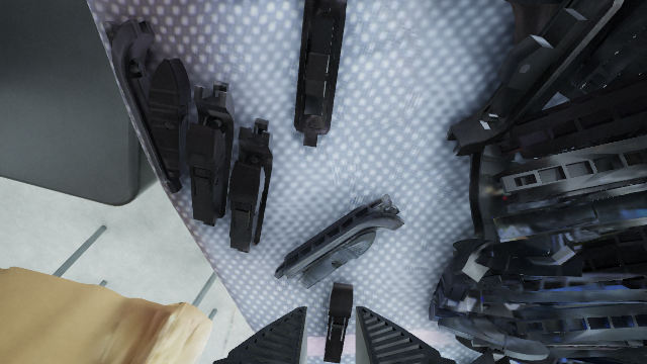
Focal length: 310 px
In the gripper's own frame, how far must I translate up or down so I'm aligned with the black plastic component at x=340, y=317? The up/down move of the end effector in its own frame that lines it up with the black plastic component at x=340, y=317 is 1.0 centimetres down.
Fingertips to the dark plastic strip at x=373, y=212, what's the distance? About 6.1 centimetres from the dark plastic strip at x=373, y=212.
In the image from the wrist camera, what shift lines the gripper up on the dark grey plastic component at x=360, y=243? Move the gripper 1.5 centimetres to the right and 4.1 centimetres up.
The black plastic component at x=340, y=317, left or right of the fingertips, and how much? 0.6 centimetres to the right, approximately.
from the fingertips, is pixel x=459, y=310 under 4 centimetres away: No.
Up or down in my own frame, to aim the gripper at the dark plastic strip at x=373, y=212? To aim directly at the dark plastic strip at x=373, y=212, the end effector must shift, in its own frame, up.
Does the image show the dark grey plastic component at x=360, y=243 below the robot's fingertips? No.
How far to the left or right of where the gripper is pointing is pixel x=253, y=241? Roughly 4.3 centimetres to the left for pixel x=253, y=241.
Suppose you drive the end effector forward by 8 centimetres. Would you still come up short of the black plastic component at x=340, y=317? No.
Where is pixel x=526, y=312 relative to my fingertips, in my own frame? Roughly 9.8 centimetres to the right, 0.6 centimetres up and 1.0 centimetres forward.
